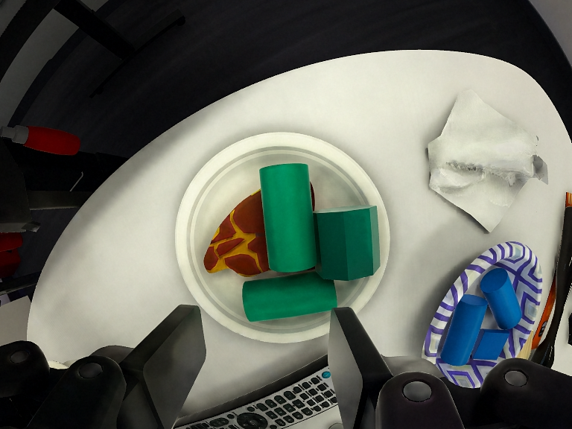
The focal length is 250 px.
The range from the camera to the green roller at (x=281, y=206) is 133 mm.
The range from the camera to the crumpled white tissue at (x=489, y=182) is 166 mm.
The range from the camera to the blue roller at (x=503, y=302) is 145 mm.
